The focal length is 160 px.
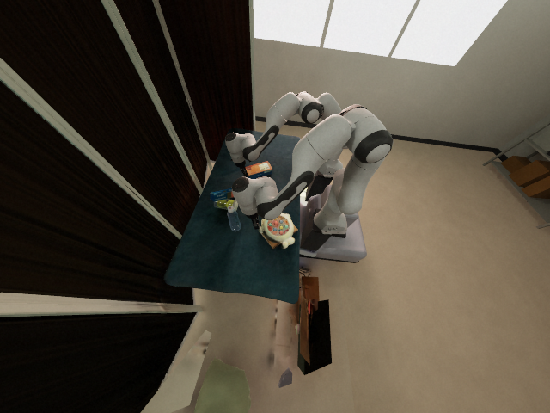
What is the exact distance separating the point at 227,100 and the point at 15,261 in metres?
1.542

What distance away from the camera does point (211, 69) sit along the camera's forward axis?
1.283m

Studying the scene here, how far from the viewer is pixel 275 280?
877mm

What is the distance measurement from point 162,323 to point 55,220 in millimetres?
689

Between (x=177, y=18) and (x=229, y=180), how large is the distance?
112.3 cm

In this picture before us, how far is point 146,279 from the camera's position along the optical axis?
2.575ft

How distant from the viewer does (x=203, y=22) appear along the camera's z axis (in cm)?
107.4

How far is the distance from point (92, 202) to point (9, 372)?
45.8 centimetres

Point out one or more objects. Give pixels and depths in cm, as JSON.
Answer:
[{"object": "white toy", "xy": [282, 235], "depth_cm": 95.8}]

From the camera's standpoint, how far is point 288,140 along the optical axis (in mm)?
1548

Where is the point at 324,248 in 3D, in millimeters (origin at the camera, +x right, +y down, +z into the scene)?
(429, 362, 1401)

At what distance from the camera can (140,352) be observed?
739mm

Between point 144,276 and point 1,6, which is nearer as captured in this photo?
point 1,6

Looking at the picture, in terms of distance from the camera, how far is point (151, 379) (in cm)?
90.5

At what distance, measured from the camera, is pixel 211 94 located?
56.80 inches

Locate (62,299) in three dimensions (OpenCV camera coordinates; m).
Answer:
(-0.547, 0.240, 0.415)

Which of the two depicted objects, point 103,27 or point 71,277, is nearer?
point 71,277

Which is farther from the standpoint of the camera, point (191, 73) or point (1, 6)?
point (191, 73)
